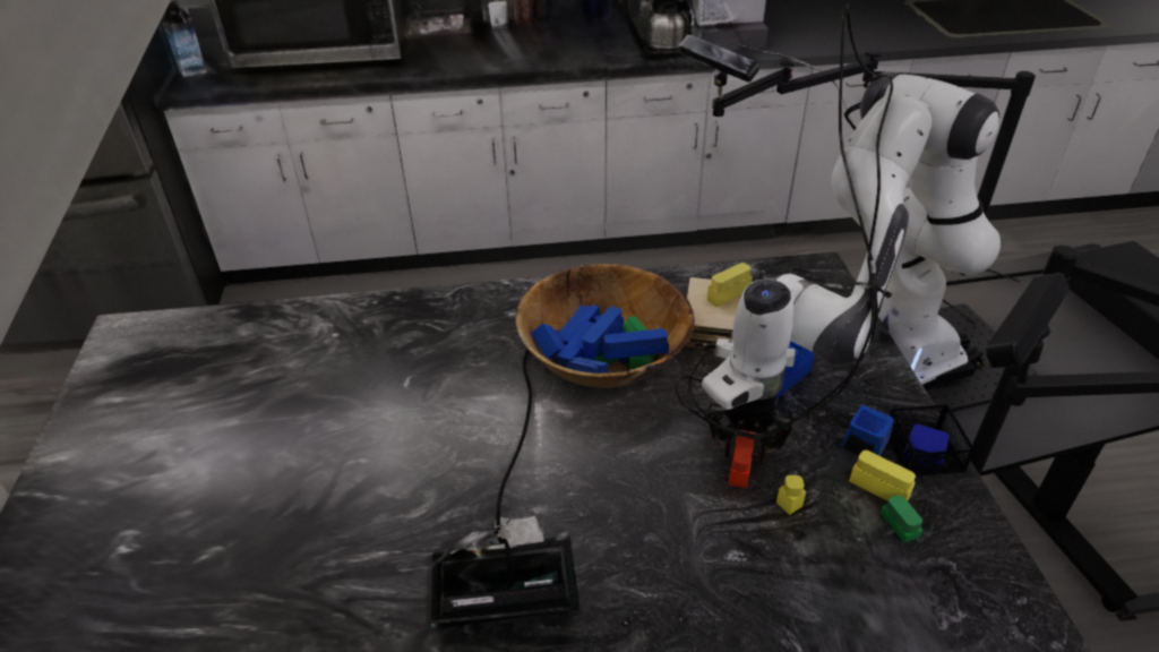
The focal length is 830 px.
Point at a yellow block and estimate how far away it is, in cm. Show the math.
Location: (737, 280)
Edge pixels: (707, 295), (750, 274)
Size in pixels = √((750 - 707)² + (295 - 274)²) = 48 px
Real size ≈ 9.9 cm
Depth = focal length × real size / size in pixels = 830 × 9.9 / 48 = 171.2 cm
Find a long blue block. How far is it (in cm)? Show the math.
Location: (641, 343)
Edge pixels: (602, 347), (667, 340)
Size in pixels = √((667 - 602)² + (347 - 340)²) = 65 px
Real size ≈ 12.7 cm
Depth = focal length × real size / size in pixels = 830 × 12.7 / 65 = 162.2 cm
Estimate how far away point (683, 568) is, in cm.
130.4
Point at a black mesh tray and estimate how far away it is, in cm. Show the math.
Location: (946, 408)
Edge pixels: (928, 405), (933, 473)
Size in pixels = √((933 - 928)² + (473 - 405)²) = 68 px
Real size ≈ 12.5 cm
Depth = focal length × real size / size in pixels = 830 × 12.5 / 68 = 152.6 cm
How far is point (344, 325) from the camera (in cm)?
177.5
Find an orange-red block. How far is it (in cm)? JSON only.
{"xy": [737, 464], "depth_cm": 139.6}
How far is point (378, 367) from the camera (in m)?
1.671
